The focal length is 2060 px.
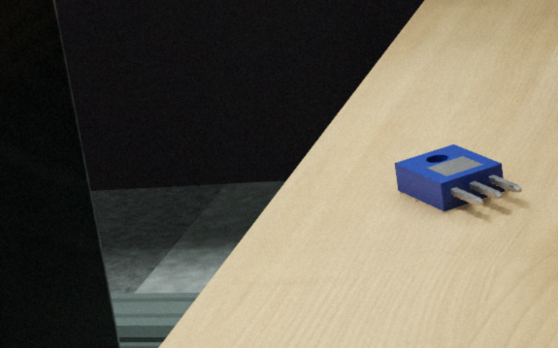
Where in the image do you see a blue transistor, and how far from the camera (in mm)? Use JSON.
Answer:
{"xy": [418, 175], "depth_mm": 733}

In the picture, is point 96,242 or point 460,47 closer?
point 460,47

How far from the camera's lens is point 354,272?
68.4 cm

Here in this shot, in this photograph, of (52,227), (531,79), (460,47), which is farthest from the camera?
(52,227)

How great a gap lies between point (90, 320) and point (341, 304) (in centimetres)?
37.4

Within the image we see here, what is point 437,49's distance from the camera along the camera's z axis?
91.8 cm

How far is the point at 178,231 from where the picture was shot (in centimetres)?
247.0

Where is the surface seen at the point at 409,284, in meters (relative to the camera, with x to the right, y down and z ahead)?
(0.042, 0.036, 0.668)

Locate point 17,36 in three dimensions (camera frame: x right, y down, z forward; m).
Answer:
(-0.121, -0.064, 0.950)

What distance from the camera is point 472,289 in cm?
65.7

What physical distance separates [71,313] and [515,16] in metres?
0.26

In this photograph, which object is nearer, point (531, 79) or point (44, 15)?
point (531, 79)

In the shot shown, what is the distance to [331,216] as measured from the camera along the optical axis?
0.74 meters

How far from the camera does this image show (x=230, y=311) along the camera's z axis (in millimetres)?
669

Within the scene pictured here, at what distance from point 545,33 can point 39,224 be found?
25.1 cm

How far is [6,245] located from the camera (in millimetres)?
929

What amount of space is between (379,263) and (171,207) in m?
1.87

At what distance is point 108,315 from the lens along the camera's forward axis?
3.401 ft
